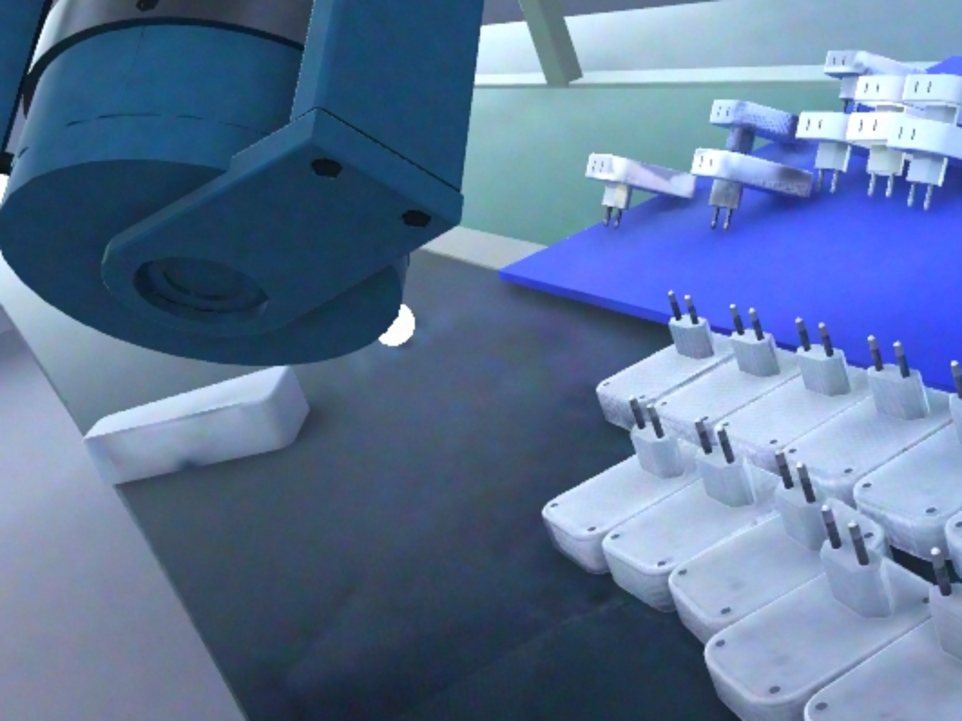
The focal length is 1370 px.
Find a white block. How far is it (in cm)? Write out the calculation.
Location: (230, 433)
Edges: (92, 461), (306, 399)
Size in pixels = √((306 − 92)² + (461 − 399)²) = 223 px
Actual size ≈ 15.5 cm
Distance = focal length × actual size / size in pixels = 1370 × 15.5 / 223 = 95.2 cm
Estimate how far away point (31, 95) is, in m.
0.258
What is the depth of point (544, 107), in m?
1.961
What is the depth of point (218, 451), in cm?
95.3
